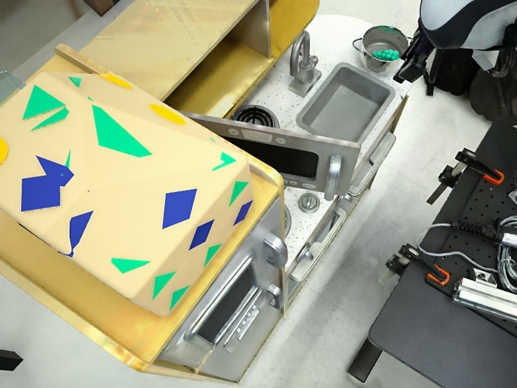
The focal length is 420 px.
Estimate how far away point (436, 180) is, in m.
1.72
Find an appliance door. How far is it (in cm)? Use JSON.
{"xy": [212, 324], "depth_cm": 61.8}
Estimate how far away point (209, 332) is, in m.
0.63
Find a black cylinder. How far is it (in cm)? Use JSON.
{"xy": [508, 234], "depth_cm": 81.1}
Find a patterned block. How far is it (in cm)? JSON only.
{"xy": [99, 207], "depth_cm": 34.7}
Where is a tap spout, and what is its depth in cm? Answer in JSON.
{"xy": [305, 35], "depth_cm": 96.4}
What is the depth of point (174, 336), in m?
0.50
